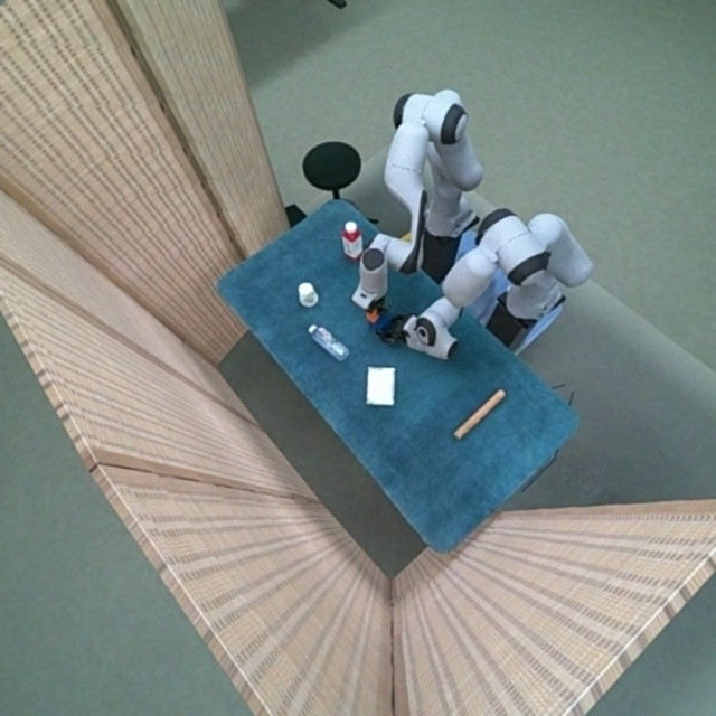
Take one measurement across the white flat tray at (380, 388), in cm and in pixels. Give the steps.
Physical size ~ 14.3 cm
Opposite edges: (379, 404), (381, 368)
Size in pixels = sqrt((381 - 379)**2 + (404 - 368)**2) = 36 px
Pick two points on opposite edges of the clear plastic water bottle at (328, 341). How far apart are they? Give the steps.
Physical size ~ 16.6 cm
Opposite edges: (313, 329), (345, 356)
Size in pixels = sqrt((345 - 313)**2 + (356 - 329)**2) = 42 px
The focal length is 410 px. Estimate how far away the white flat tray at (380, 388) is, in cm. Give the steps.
Distance = focal length * physical size / size in pixels = 410 * 14.3 / 36 = 162.9 cm
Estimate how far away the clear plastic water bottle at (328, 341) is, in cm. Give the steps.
Distance = focal length * physical size / size in pixels = 410 * 16.6 / 42 = 162.0 cm
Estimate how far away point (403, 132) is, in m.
1.122
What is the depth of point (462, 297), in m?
1.155
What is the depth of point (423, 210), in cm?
121.6
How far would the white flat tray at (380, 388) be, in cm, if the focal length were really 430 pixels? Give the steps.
Distance = focal length * physical size / size in pixels = 430 * 14.3 / 36 = 170.8 cm
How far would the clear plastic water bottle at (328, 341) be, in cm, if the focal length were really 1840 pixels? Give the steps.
Distance = focal length * physical size / size in pixels = 1840 * 16.6 / 42 = 727.2 cm
